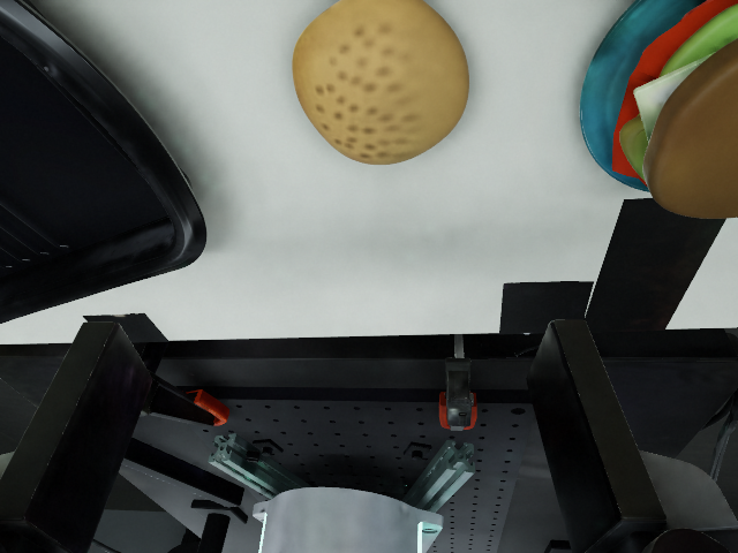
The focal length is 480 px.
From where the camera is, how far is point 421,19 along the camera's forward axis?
163 millimetres

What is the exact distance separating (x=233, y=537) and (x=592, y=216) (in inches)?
32.21

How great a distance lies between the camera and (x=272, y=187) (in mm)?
238

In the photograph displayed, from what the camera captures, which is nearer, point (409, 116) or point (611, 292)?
point (409, 116)

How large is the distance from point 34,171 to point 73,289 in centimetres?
6.5

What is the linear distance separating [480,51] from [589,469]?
157 mm

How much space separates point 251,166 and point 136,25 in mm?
72

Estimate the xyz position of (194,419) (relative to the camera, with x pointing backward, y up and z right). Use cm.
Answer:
(-37.9, -11.4, -13.9)

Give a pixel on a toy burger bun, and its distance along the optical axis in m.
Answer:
(356, 62), 0.167 m

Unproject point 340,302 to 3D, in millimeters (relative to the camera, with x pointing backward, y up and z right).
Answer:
(-303, -17, -18)

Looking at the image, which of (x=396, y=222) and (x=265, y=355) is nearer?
(x=396, y=222)

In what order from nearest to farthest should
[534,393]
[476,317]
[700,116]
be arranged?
[534,393] → [700,116] → [476,317]

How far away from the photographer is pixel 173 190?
204 millimetres

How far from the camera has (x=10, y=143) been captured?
0.748ft

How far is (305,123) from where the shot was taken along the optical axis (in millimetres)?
210

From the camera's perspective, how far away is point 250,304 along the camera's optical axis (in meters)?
0.313

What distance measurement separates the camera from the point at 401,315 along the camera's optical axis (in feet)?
1.008

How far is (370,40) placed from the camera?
164 mm
